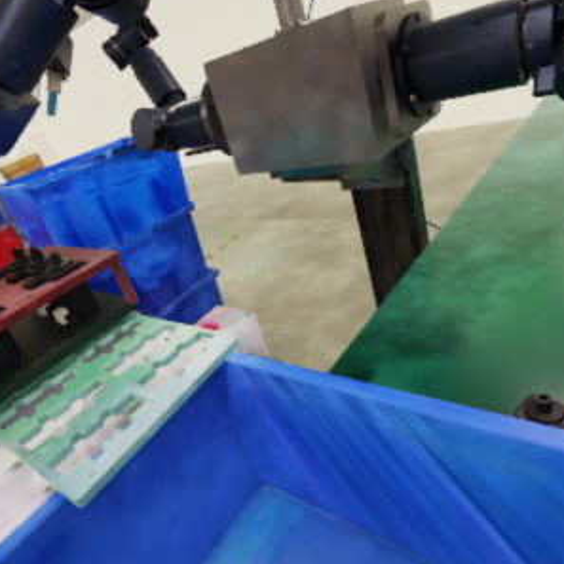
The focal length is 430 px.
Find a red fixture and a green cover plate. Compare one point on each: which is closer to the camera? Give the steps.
Red fixture: at (63, 340), depth ≈ 48.1 cm
Green cover plate: at (92, 420), depth ≈ 37.8 cm
Comparison: 37.8 < 48.1
Closer to the camera: green cover plate
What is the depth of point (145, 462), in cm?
36.7
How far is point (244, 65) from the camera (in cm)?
68.7
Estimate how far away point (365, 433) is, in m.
0.335
